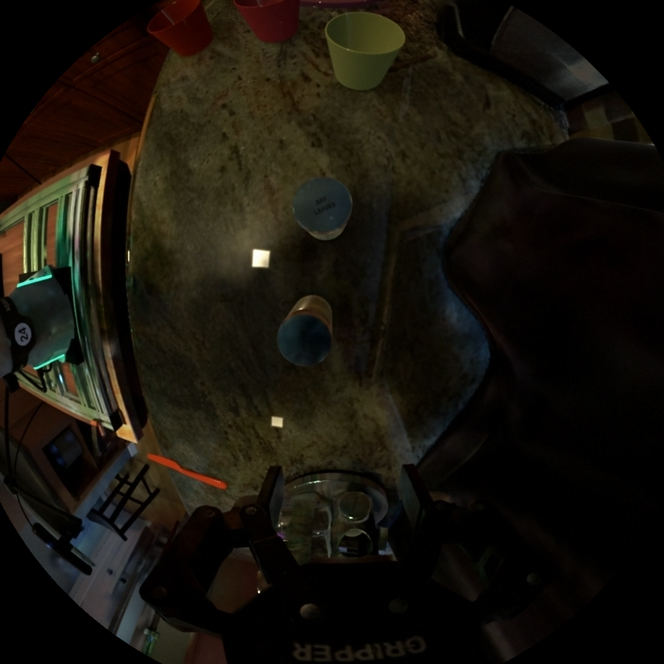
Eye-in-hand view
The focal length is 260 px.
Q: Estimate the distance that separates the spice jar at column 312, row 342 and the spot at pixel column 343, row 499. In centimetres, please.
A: That's roughly 25.0 cm.
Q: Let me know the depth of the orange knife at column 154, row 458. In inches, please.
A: I'd estimate 14.5 in.
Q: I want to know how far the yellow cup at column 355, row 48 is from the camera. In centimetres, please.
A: About 16.6 cm.
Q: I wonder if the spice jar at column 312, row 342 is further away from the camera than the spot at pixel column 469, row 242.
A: Nope.
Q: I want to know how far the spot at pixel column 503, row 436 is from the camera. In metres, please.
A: Maybe 0.289 m.
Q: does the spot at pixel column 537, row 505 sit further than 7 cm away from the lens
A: Yep.
